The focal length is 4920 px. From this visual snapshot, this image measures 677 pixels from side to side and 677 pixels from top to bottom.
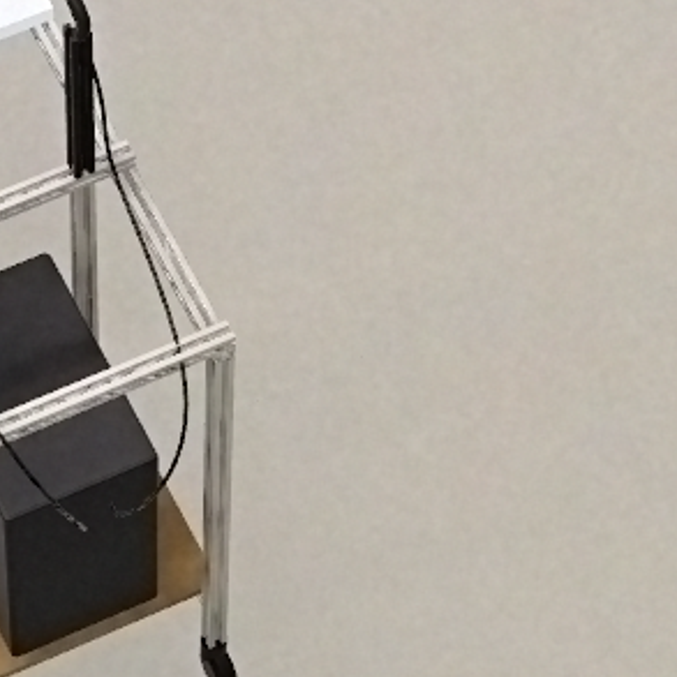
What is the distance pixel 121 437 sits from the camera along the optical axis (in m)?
4.617

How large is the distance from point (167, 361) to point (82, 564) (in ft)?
1.301

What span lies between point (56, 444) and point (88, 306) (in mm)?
324

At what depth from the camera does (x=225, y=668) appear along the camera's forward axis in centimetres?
497.1

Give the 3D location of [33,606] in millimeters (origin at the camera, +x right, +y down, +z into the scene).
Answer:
(-294, 259, 4749)

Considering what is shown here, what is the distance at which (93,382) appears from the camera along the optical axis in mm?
4379

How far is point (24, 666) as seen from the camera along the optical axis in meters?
4.834

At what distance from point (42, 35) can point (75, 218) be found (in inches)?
9.32

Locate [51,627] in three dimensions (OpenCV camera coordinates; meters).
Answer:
(-0.280, 0.282, 4.808)

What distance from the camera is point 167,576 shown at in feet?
16.020

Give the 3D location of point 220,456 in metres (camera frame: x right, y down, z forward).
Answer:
(-0.110, 0.110, 4.609)

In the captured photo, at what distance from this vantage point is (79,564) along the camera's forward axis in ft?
15.486

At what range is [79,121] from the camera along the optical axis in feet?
14.419

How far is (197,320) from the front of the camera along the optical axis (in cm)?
443.6

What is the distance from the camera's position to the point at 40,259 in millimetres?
4707
